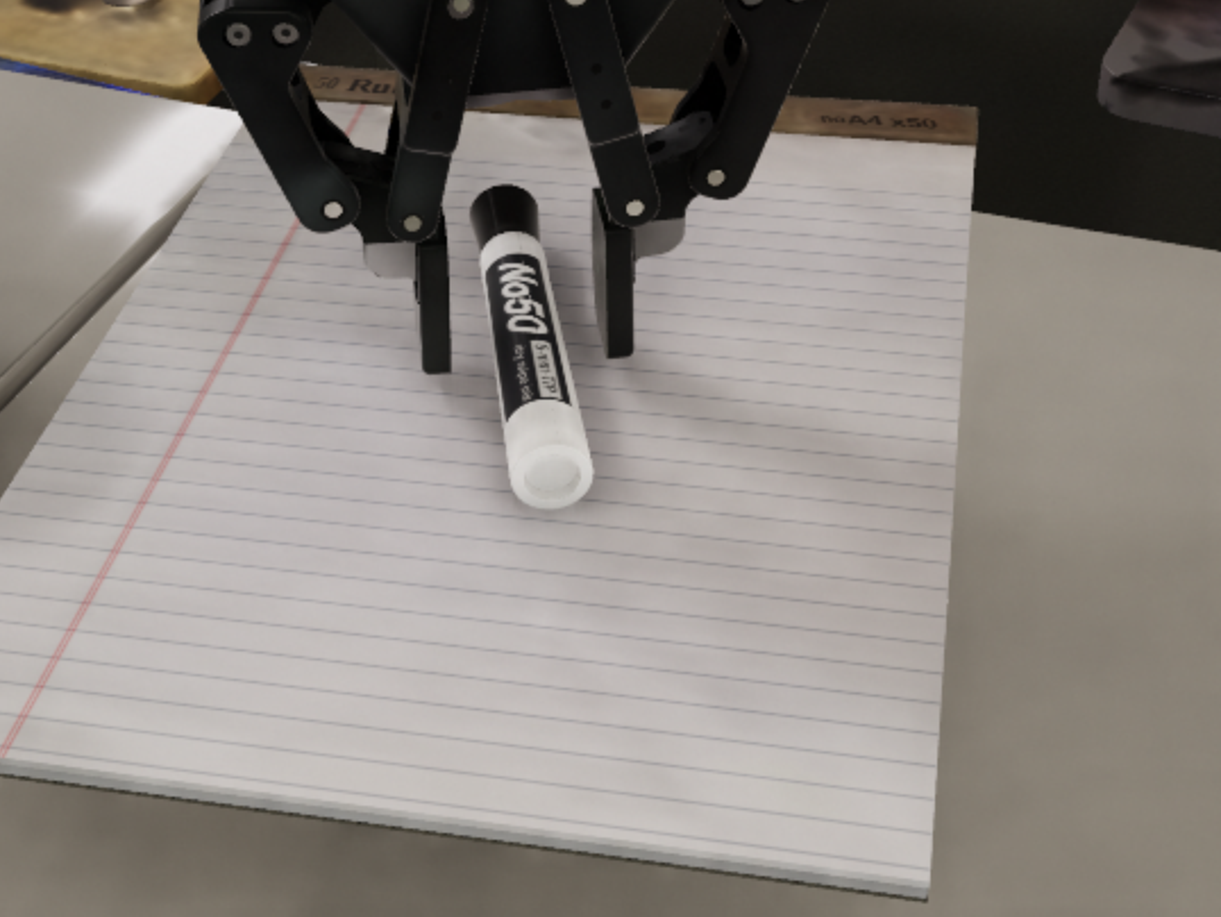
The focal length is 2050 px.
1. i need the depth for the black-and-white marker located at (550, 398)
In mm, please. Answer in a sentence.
It's roughly 466 mm from the lens.
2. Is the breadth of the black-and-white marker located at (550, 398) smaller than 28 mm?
yep
